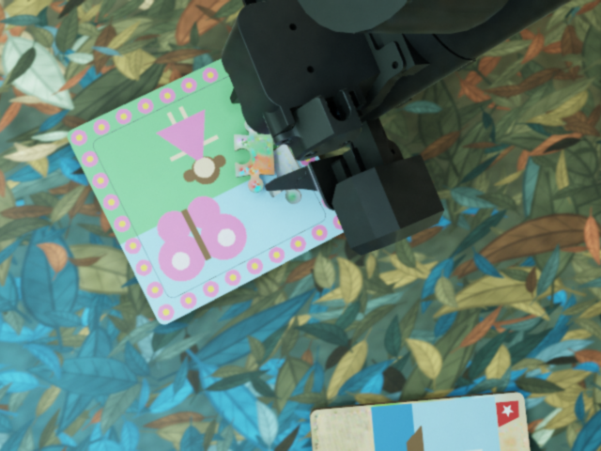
From the lens, the spot at column 83, row 3 is about 37.1 cm away.
The spot at column 1, row 177 appears at a camera distance of 35.3 cm.
The 3D distance between the spot at column 83, row 3 and the spot at column 446, row 130 comes to 27.5 cm.
As far as I can tell, the spot at column 224, row 432 is 35.1 cm from the camera.
The 3D distance between the spot at column 1, row 177 and the spot at column 254, row 262 comes to 18.2 cm.
